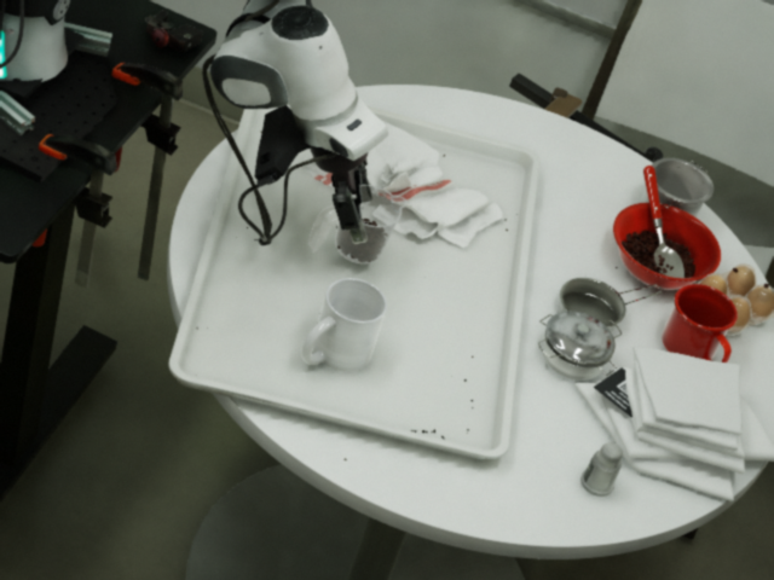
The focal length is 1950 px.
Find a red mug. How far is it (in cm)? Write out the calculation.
Position in the image: (683, 331)
Opposite edges: (670, 314), (730, 327)
Size in the image = √((730 - 670)² + (327 - 314)²) = 61 px
Actual size ≈ 8.6 cm
Depth = focal length · actual size / size in the image = 1950 · 8.6 / 61 = 274.9 cm
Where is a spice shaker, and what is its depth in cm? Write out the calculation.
Position in the image: (599, 479)
Opposite edges: (585, 468), (615, 481)
Size in the image = √((615 - 585)² + (481 - 468)²) = 33 px
Actual size ≈ 4.1 cm
Depth = focal length · actual size / size in the image = 1950 · 4.1 / 33 = 242.3 cm
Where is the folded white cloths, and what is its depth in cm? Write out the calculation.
Position in the image: (689, 378)
Opposite edges: (643, 382), (740, 399)
Size in the image = √((740 - 643)² + (399 - 382)²) = 98 px
Actual size ≈ 13.4 cm
Depth = focal length · actual size / size in the image = 1950 · 13.4 / 98 = 266.6 cm
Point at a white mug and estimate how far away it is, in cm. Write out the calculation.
Position in the image: (331, 340)
Opposite edges: (331, 368), (360, 279)
Size in the image = √((360 - 331)² + (368 - 279)²) = 94 px
Actual size ≈ 12.4 cm
Depth = focal length · actual size / size in the image = 1950 · 12.4 / 94 = 257.2 cm
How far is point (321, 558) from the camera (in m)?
3.24
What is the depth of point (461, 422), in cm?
254.8
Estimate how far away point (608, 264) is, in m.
2.85
